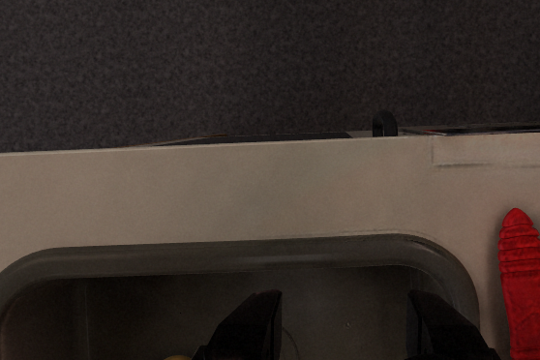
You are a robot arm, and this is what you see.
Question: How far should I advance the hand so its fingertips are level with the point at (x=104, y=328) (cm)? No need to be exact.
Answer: Close to 11 centimetres.

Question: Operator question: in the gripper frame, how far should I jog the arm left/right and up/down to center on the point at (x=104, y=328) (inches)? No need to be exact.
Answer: The gripper should go 6 inches to the left and 2 inches down.

